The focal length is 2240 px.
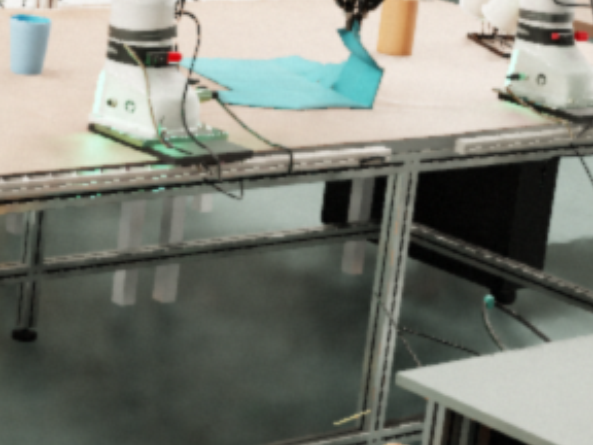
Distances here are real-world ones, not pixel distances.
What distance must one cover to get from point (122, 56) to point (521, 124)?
909 millimetres

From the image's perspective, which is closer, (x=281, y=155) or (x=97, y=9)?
(x=281, y=155)

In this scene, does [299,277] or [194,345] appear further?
[299,277]

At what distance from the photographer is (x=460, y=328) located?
559.4 centimetres

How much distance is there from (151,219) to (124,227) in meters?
0.831

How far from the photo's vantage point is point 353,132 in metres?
4.089

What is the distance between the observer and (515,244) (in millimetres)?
5705

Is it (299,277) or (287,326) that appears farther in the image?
(299,277)

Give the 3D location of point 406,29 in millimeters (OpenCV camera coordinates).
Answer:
(239, -418, 4865)

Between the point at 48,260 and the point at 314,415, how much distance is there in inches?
28.88

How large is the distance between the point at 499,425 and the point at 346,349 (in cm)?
203.4

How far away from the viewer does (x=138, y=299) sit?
5.502 m

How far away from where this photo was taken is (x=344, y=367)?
519.0 centimetres

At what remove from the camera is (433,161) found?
4.182 meters

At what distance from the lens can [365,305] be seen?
5683 mm

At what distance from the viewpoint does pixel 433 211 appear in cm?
586.6

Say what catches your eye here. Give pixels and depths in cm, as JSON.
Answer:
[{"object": "blue cup", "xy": [31, 54], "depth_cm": 421.5}, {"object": "bamboo cup", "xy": [394, 17], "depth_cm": 485.6}]

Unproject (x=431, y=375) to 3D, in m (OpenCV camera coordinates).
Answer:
(0.207, 0.235, 3.447)
